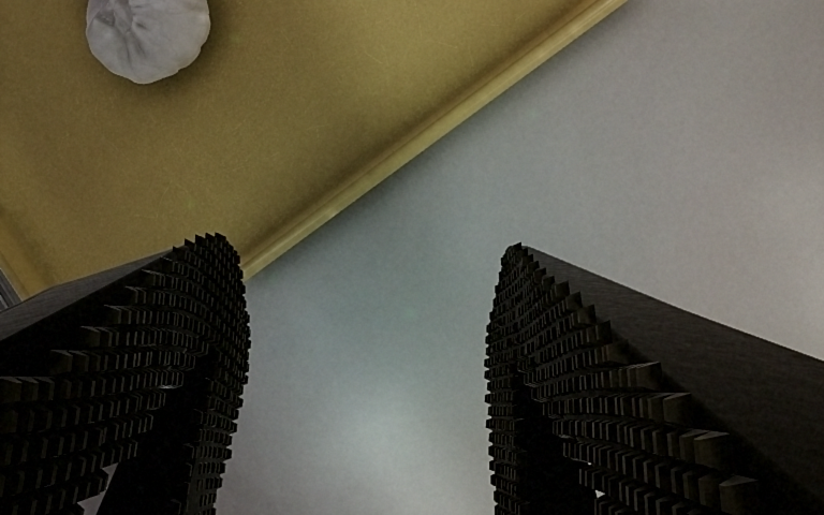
Distance the end effector must still advance to draw even with the point at (681, 218)? Use centimeters. Number only.
10.3
Distance the end effector must still advance to draw even with the point at (72, 14)? Use centimeters. Number only.
17.7
Distance the end effector must still advance to draw even with the point at (626, 223)? Use centimeters. Number only.
10.6
What planar move lines the claw up with the point at (72, 14), no forward motion? Use centimeters. Number only. Positive means right and up.
[-12.1, +0.1]
